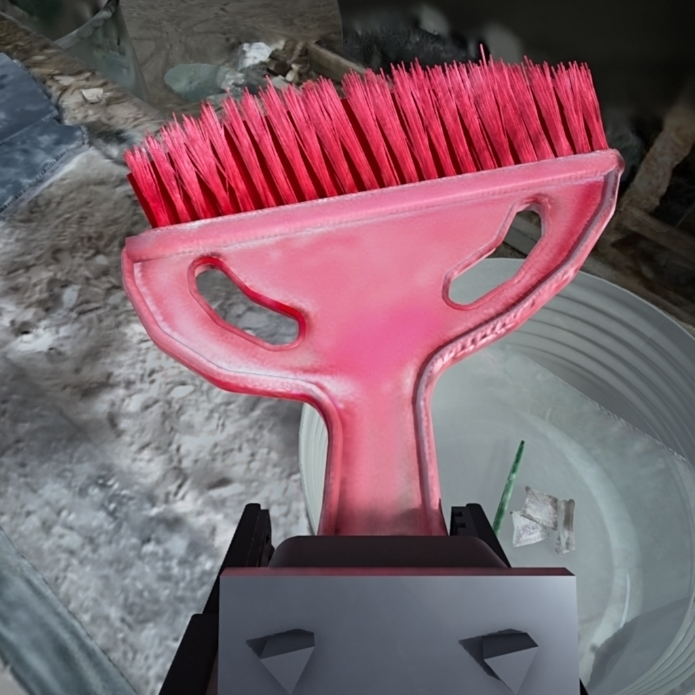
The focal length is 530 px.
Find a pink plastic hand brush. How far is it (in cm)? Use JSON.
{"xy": [381, 218], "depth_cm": 17.8}
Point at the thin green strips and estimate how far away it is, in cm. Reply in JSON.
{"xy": [502, 505], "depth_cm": 30.9}
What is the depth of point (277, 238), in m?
0.174
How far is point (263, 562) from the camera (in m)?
0.118
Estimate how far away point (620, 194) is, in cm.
130.4
